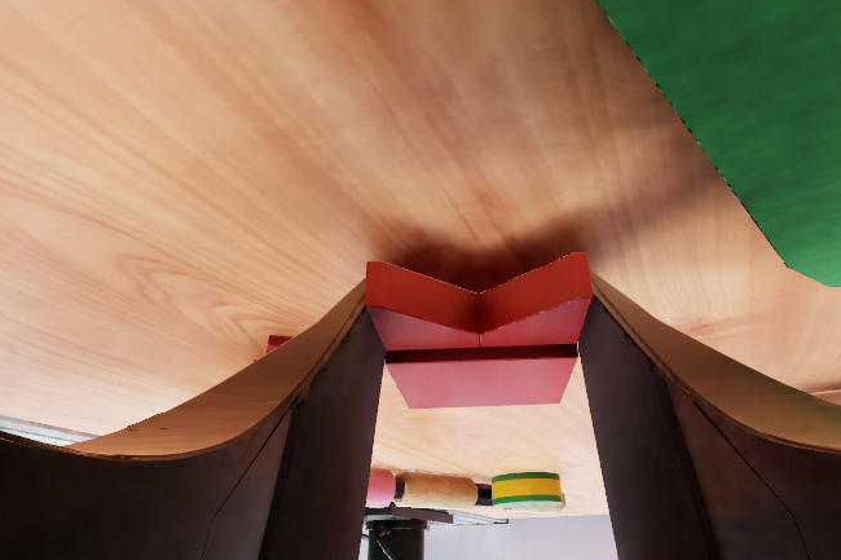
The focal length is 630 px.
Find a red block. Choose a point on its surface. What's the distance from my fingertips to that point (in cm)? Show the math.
Where the fingertips would meet: at (478, 272), depth ~ 14.0 cm
Red block: at (535, 322), depth ~ 13.0 cm
Ahead = object depth - fingertip depth = 13.0 - 14.0 = -1.0 cm
Right of the fingertips ~ 1.2 cm
Down from the fingertips ~ 1.0 cm
Straight-line distance = sqrt(ahead**2 + right**2 + down**2) = sqrt((-1.0)**2 + 1.2**2 + 1.0**2) = 1.9 cm
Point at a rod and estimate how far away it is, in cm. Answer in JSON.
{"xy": [452, 493], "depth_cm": 46.5}
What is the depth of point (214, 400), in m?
0.078
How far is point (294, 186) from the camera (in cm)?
11.5
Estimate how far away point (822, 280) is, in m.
0.123
